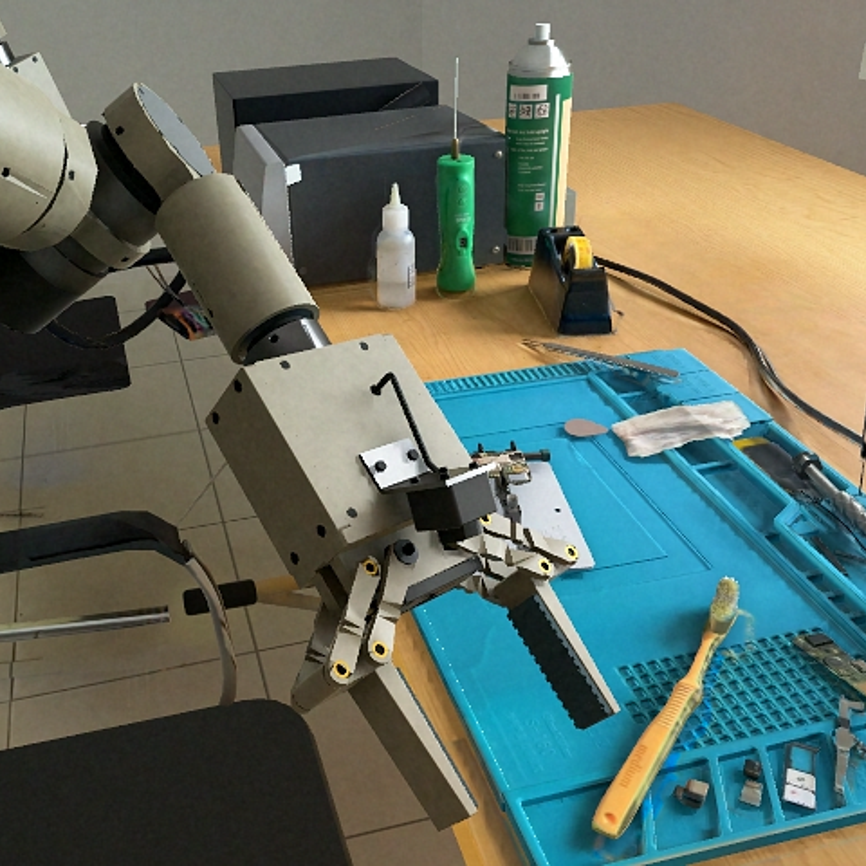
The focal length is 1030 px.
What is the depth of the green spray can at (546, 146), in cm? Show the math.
Real span: about 5.8 cm
Edges: (509, 145), (568, 148)
Span in the image = sqrt((568 - 509)^2 + (148 - 145)^2) = 59 px
Distance from the camera = focal length * real span / span in the image = 1030 * 5.8 / 59 = 101.3 cm
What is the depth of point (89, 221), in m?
0.45
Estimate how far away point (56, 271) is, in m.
0.47
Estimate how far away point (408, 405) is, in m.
0.42
